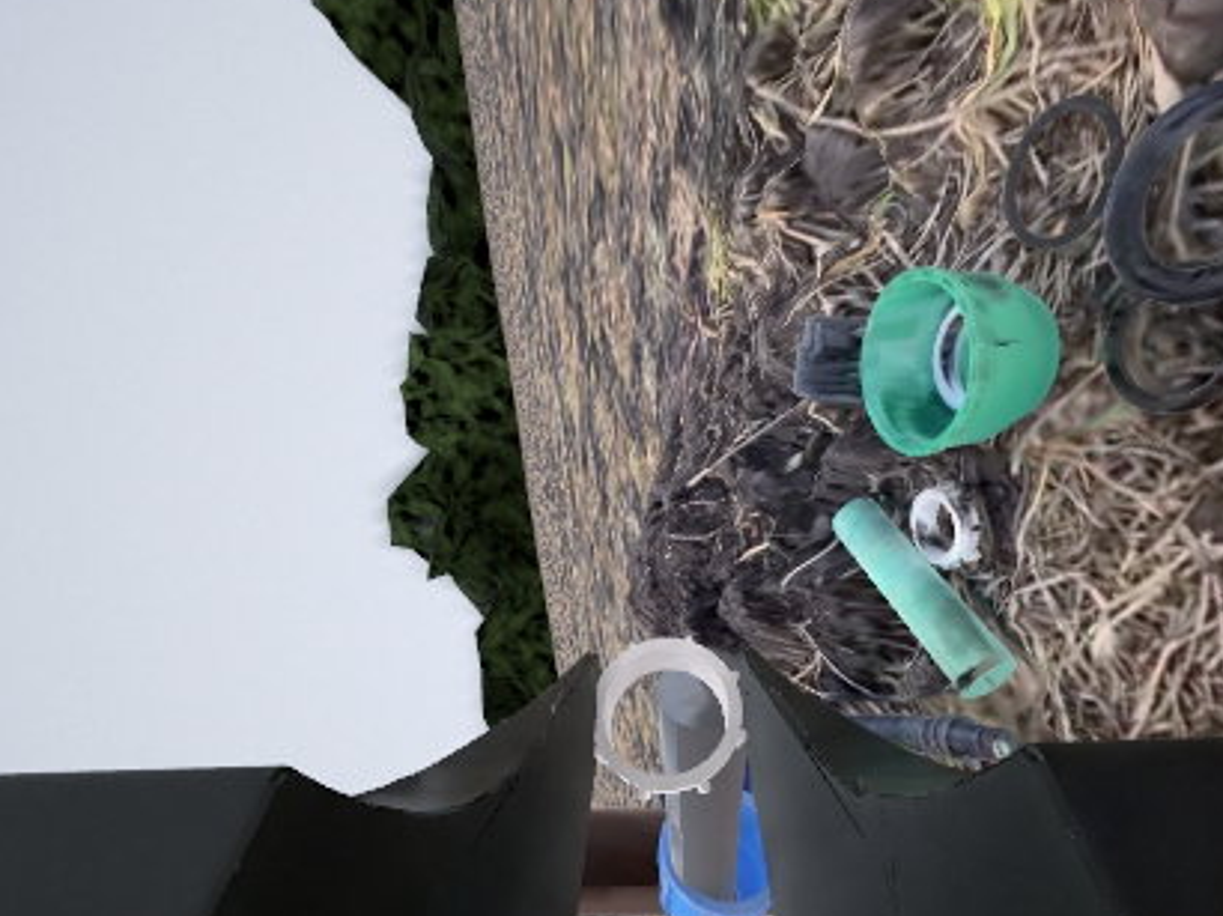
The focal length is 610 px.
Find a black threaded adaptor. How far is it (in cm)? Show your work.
Pixel: (824, 359)
Edges: (828, 402), (831, 316)
Size in the image = √((831 − 828)² + (402 − 316)²) = 86 px
Physical size ≈ 3.7 cm
Distance from the camera = focal length × physical size ÷ size in the image = 610 × 3.7 ÷ 86 = 26.2 cm
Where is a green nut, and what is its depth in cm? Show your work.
Pixel: (1006, 356)
Edges: (859, 361), (1058, 361)
Size in the image = 1058 − 859 = 199 px
Physical size ≈ 7.3 cm
Distance from the camera = focal length × physical size ÷ size in the image = 610 × 7.3 ÷ 199 = 22.4 cm
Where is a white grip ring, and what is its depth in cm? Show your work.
Pixel: (705, 666)
Edges: (660, 639), (674, 793)
Size in the image = √((674 − 660)² + (793 − 639)²) = 155 px
Physical size ≈ 3.4 cm
Distance from the camera = focal length × physical size ÷ size in the image = 610 × 3.4 ÷ 155 = 13.4 cm
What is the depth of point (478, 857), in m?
0.064
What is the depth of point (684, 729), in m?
0.161
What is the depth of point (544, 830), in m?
0.090
